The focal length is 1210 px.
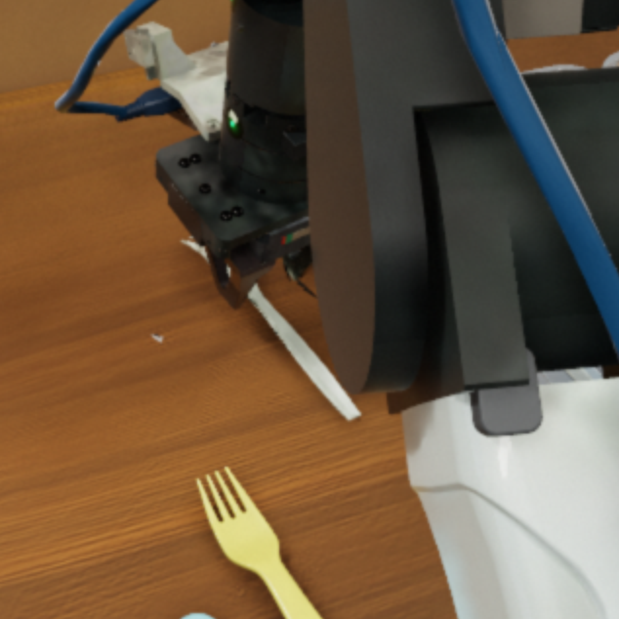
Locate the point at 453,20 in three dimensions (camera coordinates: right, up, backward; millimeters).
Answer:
(26, 53, -226)

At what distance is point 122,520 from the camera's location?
570mm

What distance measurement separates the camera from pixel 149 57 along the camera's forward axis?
597mm

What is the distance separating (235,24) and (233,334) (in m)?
0.208

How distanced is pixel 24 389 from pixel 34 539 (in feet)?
0.315

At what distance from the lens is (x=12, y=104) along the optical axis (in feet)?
2.651

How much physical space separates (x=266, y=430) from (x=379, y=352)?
0.390 m

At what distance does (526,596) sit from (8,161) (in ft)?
1.984

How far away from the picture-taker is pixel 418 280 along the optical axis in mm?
224

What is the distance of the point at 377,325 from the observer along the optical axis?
0.226m

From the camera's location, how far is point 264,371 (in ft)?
2.116

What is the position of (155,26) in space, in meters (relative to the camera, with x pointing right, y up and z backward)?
(-0.078, 0.142, -0.605)

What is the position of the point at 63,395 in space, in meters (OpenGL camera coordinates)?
(-0.128, -0.045, -0.624)

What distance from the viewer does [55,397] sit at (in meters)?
0.622

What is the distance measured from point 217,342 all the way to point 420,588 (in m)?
0.180

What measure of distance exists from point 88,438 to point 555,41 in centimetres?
48.5

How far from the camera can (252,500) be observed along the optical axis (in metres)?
0.584

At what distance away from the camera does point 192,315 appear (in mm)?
672
